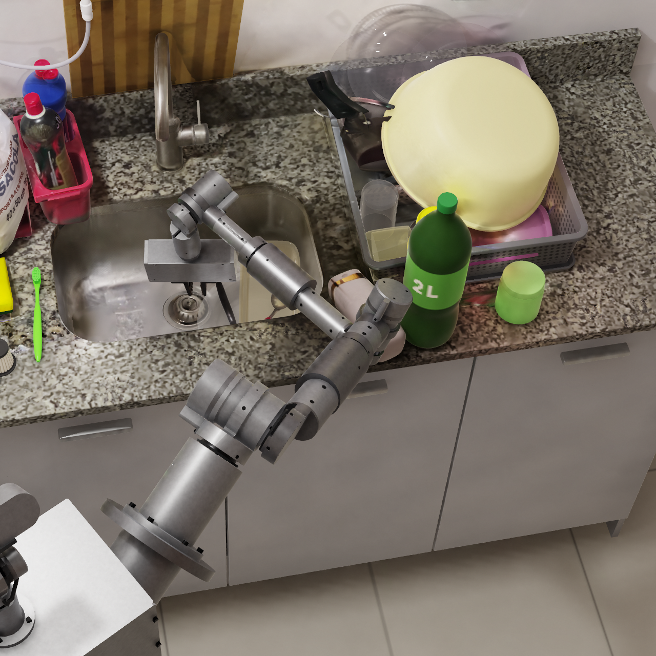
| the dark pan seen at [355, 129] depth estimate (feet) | 8.3 |
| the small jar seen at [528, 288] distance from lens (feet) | 8.0 |
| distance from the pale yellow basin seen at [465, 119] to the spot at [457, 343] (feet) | 1.2 |
